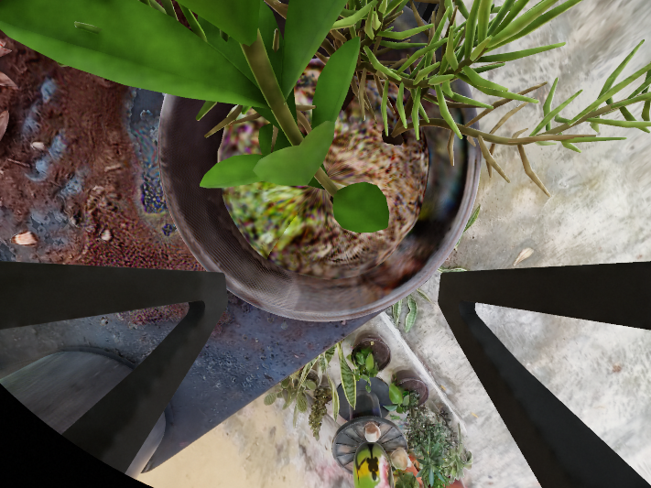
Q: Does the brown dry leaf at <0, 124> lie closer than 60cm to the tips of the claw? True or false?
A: True.
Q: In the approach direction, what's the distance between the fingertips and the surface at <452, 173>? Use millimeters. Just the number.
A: 46
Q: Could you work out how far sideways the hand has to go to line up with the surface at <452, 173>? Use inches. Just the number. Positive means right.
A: 2.8
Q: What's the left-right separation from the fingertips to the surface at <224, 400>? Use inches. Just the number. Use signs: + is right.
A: -6.0
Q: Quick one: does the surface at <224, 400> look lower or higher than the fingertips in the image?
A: Lower.
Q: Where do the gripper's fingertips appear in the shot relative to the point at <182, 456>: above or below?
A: Above.
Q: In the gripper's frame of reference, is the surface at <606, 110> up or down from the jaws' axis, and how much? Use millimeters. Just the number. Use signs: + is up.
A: 71
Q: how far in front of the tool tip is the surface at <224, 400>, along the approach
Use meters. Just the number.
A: 0.151
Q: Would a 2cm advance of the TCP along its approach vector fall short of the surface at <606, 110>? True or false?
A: False.
